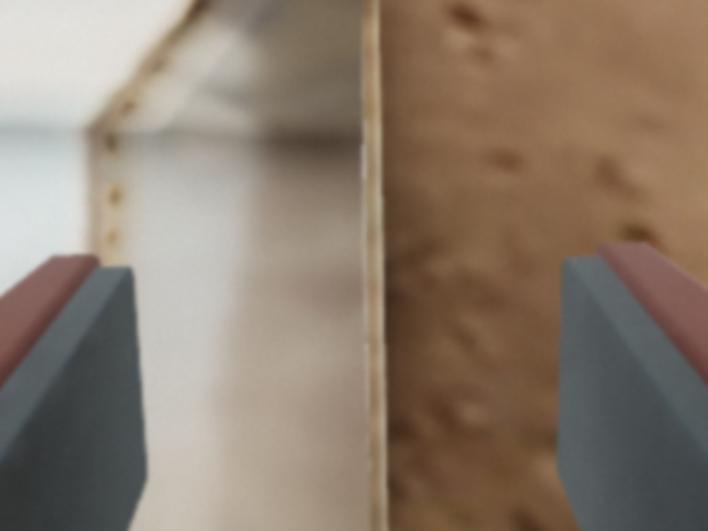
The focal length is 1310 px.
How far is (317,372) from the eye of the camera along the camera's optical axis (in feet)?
0.523

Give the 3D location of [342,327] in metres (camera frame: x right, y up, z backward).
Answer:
(-0.001, -0.008, -0.161)

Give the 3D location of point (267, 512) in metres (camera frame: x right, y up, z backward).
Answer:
(-0.010, -0.030, -0.155)

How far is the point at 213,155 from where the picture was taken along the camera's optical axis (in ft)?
0.542

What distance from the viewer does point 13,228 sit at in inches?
6.39

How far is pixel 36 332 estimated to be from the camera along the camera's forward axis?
3.46 inches

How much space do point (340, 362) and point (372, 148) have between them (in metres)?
0.065

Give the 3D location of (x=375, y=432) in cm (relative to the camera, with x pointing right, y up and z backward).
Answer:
(0.1, -1.2, -9.3)

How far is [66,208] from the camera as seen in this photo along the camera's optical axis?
0.535 ft

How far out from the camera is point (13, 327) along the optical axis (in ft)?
0.288

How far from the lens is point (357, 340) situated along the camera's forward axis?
160 mm

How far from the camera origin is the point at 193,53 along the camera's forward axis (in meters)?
0.145

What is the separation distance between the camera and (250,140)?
166mm
